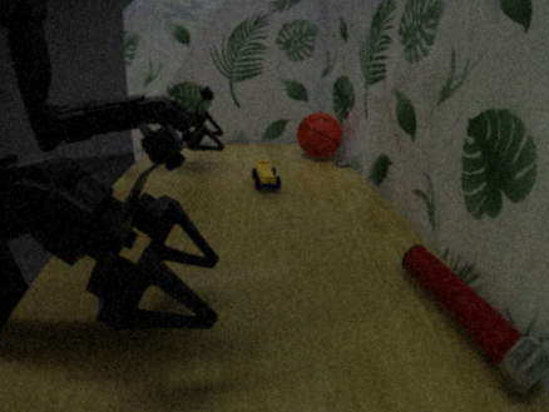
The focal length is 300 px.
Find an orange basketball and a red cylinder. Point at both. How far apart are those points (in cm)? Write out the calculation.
Orange basketball: at (316, 142), depth ~ 77.3 cm
Red cylinder: at (495, 341), depth ~ 22.0 cm
Gap across the image ~ 34.3 cm
Depth gap = 77.3 - 22.0 = 55.3 cm
Straight-line distance = sqrt(gap across the image**2 + depth gap**2) = sqrt(34.3**2 + 55.3**2) = 65.1 cm
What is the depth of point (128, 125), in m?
0.663
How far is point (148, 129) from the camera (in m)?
0.215
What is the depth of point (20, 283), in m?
0.590
